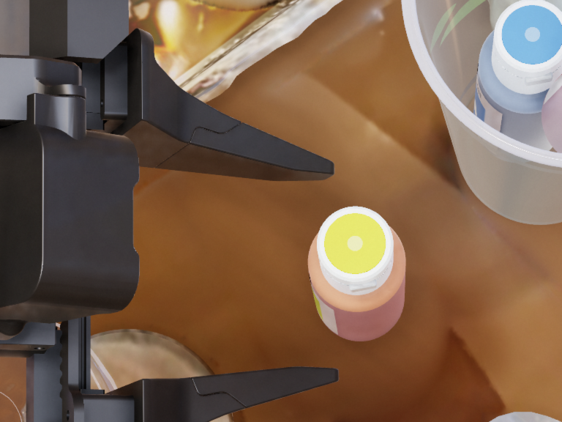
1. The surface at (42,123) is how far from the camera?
22.9 inches
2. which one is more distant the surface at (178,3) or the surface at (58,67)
the surface at (178,3)
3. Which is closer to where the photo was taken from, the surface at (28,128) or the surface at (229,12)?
the surface at (28,128)
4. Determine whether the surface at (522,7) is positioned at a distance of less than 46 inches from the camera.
yes
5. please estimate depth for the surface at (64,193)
22.7 inches
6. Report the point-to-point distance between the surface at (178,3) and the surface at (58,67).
6.4 inches
